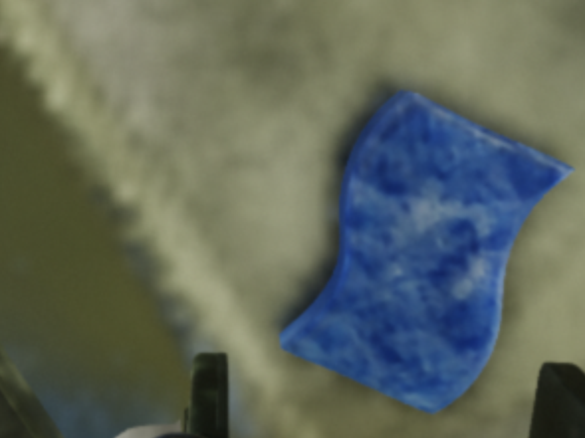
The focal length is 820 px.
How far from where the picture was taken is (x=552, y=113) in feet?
1.10

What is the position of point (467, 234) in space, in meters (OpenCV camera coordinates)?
(0.065, 0.006, 0.322)

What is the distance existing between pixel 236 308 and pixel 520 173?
0.400 feet

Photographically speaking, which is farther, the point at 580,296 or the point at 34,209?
the point at 580,296

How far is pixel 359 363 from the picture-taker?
0.33m

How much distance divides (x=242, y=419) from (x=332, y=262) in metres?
0.07

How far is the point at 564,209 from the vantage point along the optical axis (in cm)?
34.3

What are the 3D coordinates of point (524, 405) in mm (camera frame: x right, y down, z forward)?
(95, 78, 352)

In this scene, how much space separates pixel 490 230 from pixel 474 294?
1.00 inches

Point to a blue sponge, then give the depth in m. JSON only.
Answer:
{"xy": [375, 308], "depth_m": 0.326}

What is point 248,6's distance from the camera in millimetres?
316

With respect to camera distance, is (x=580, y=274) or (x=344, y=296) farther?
(x=580, y=274)

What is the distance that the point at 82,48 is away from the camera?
0.31 m

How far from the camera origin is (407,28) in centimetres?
32.4

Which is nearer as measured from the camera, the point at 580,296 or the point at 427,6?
the point at 427,6

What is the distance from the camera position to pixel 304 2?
318 millimetres

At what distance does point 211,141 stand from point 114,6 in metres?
0.06

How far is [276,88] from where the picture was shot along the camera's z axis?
32.5 centimetres
